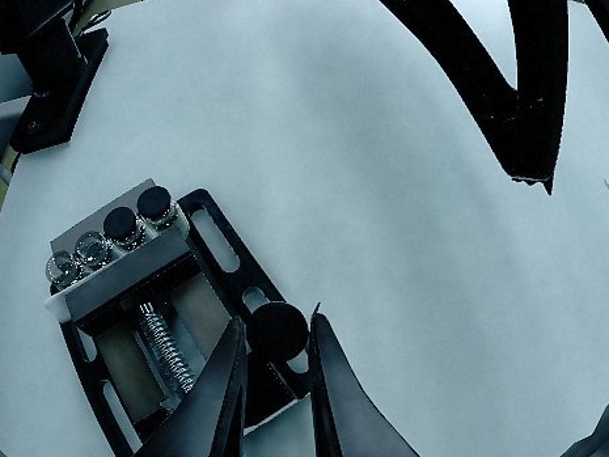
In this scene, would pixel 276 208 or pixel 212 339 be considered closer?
pixel 212 339

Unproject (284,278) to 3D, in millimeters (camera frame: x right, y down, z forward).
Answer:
(-12, 30, 213)

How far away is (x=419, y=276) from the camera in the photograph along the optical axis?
211 mm

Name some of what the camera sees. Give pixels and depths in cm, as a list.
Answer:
- black rubber stopper (286, 330): 10.3 cm
- clear glass vial (142, 236): 17.4 cm

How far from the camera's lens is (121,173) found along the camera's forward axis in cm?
25.7

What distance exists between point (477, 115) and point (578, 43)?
1.842 feet

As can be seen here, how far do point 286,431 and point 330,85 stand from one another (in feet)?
0.905

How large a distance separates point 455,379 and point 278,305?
138 millimetres

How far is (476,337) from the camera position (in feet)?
0.625

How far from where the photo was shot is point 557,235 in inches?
8.76

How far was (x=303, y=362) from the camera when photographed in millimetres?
188

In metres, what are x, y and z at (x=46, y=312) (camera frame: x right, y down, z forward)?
(-0.183, 0.061, 0.199)

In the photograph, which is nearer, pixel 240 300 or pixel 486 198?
pixel 240 300

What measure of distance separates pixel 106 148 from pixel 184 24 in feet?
0.713

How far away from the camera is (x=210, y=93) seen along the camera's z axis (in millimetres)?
301

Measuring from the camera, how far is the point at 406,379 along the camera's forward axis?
0.594ft

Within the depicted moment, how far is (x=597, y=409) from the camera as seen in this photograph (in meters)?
0.157

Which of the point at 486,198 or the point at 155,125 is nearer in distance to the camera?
the point at 486,198
